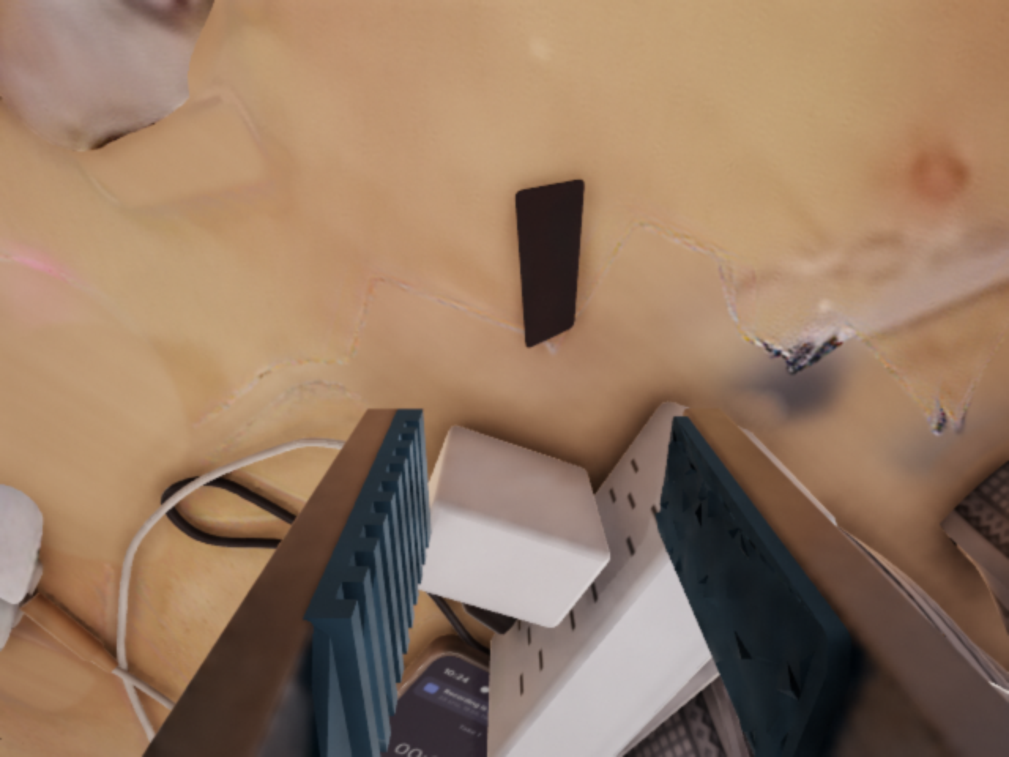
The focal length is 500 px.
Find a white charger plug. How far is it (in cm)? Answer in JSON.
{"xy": [503, 560], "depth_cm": 13.9}
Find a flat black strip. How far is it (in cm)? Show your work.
Pixel: (541, 303)
Edges: (550, 184), (550, 339)
Size in the image = 339 - 184 = 155 px
Real size ≈ 4.6 cm
Depth = focal length × real size / size in the image = 500 × 4.6 / 155 = 14.8 cm
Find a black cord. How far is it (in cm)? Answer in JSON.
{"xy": [256, 541], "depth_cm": 19.0}
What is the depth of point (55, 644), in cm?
21.5
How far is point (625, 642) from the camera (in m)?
0.144
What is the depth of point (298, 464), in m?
0.182
